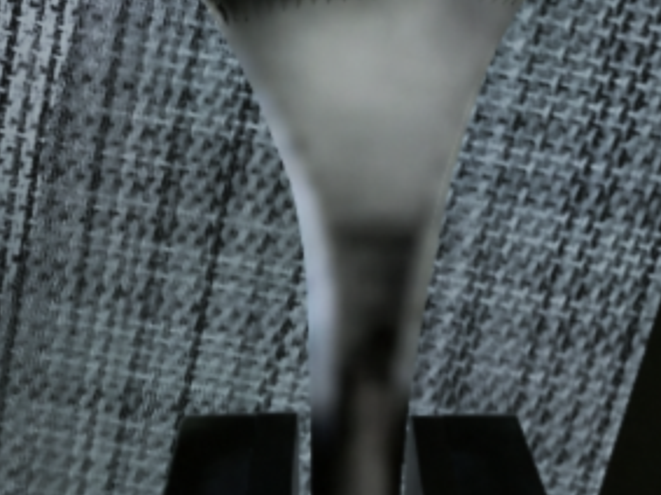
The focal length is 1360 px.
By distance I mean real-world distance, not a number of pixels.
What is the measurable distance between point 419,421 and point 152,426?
0.13m

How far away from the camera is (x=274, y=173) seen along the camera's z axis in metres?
0.20

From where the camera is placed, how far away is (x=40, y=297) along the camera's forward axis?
7.98 inches

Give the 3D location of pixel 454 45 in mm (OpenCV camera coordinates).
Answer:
(7, -11, 74)

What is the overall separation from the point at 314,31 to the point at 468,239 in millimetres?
126

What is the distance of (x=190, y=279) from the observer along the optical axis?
0.660 ft

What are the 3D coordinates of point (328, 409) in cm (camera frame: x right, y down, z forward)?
(0.0, 0.9, 7.6)

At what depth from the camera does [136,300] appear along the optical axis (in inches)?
7.98

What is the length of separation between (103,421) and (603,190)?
3.27 inches

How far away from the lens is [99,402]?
0.687 feet

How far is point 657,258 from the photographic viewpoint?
0.20 meters

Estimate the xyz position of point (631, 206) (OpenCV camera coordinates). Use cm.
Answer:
(4.3, -0.6, 19.7)

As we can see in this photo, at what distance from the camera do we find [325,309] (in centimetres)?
7.6

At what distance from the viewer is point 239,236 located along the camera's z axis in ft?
0.65

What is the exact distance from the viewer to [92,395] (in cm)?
20.9
